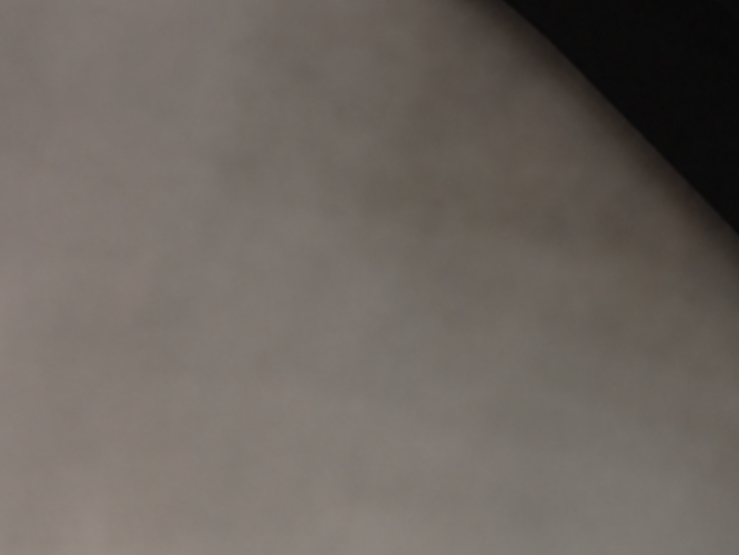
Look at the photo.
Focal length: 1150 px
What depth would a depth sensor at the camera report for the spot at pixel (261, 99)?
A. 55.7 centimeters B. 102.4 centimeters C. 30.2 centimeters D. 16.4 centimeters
D
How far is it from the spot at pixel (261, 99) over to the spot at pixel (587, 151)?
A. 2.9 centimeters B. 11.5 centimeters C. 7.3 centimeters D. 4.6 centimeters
D
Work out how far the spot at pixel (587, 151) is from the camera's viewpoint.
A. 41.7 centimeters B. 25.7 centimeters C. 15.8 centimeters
C
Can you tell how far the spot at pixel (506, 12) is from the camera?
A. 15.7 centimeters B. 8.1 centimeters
A
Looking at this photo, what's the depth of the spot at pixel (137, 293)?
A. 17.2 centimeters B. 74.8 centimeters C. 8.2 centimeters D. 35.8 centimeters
A
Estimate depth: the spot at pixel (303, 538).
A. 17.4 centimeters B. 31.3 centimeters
A
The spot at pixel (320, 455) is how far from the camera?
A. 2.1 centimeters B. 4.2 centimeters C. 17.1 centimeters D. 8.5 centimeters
C
